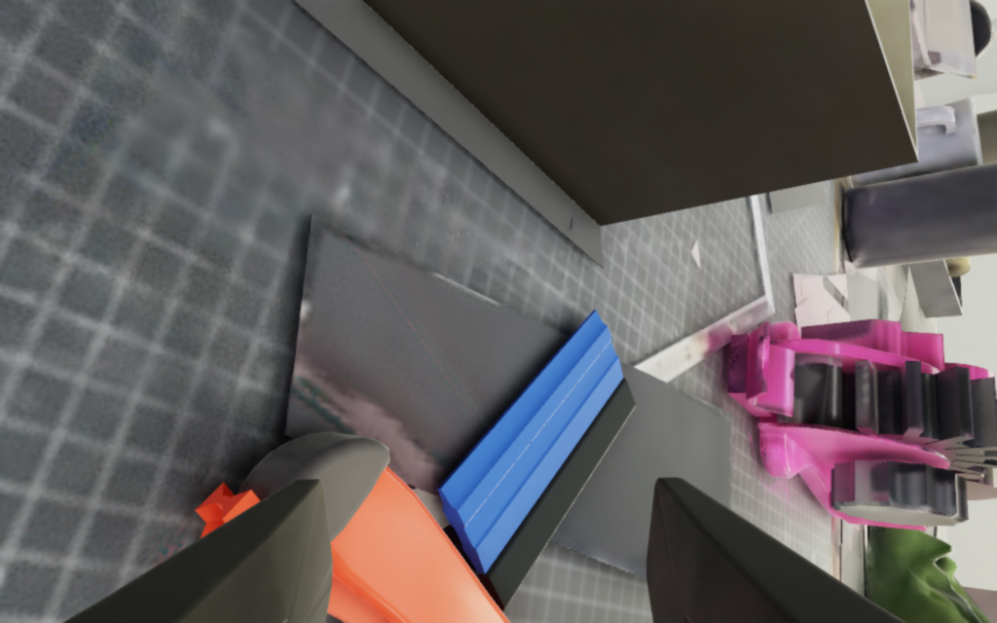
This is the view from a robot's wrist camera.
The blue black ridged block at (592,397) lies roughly 15.9 centimeters from the fingertips.
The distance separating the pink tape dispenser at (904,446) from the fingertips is 35.5 centimeters.
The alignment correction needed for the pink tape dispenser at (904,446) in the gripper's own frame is 21.4 centimeters right and 15.5 centimeters down.
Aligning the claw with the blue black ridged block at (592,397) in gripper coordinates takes 3.3 centimeters right and 6.7 centimeters down.
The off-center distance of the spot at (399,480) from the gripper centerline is 2.0 centimeters left.
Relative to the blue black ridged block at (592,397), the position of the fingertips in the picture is lower.
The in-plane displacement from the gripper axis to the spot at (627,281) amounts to 5.5 centimeters right and 4.9 centimeters down.
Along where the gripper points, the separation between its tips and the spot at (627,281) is 20.3 centimeters.
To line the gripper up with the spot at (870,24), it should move 8.5 centimeters right and 5.1 centimeters up.
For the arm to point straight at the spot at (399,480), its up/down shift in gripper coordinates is 3.9 centimeters down.
